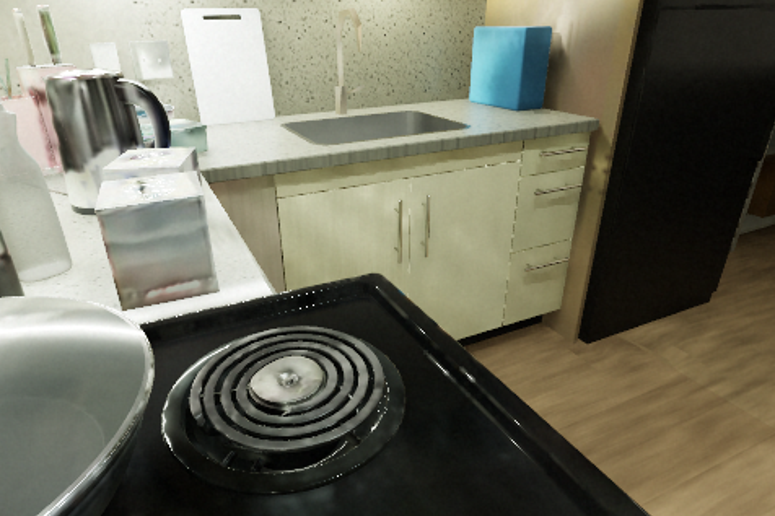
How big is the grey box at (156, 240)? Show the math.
Real span ~ 16.6 cm
Edge pixels: (144, 177), (168, 302)
Apparent span = sqrt((168 - 144)**2 + (302 - 177)**2) = 127 px
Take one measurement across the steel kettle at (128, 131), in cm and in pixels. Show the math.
Real span ~ 19.6 cm
Edge pixels: (57, 148), (169, 122)
Apparent span = sqrt((169 - 57)**2 + (148 - 122)**2) = 115 px
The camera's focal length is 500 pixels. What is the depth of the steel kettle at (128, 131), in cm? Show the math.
Depth = focal length * real span / apparent span = 500 * 19.6 / 115 = 85.2 cm
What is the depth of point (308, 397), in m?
0.38
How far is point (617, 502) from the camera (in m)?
0.29
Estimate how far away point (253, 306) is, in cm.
49.6
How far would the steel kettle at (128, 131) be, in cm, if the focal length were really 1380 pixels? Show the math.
Depth = focal length * real span / apparent span = 1380 * 19.6 / 115 = 235.2 cm
